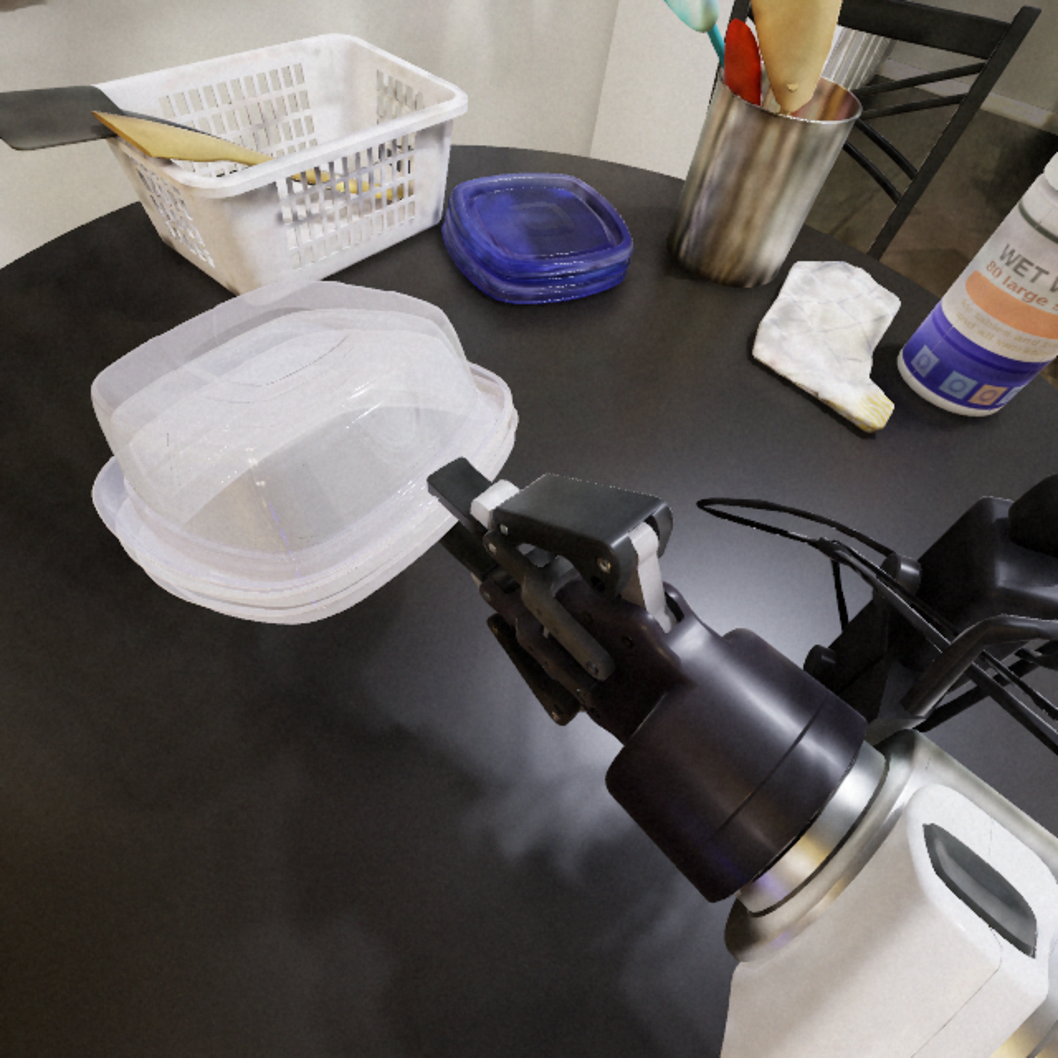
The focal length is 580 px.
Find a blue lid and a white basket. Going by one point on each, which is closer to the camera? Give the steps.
Blue lid: at (544, 212), depth ~ 60.9 cm
White basket: at (247, 255), depth ~ 47.4 cm
Comparison: 47.4 < 60.9
Closer: white basket
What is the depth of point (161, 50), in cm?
78.4
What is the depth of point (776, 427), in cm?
51.3
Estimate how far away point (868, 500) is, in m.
0.477
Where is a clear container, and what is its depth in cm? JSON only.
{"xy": [359, 389], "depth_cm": 21.8}
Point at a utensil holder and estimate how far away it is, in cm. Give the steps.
Location: (761, 214)
Edge pixels: (692, 155), (817, 194)
Size in pixels = sqrt((817 - 692)**2 + (194 - 155)**2) = 131 px
Actual size ~ 12.7 cm
Distance from the camera = focal length * actual size / size in pixels = 580 * 12.7 / 131 = 56.2 cm
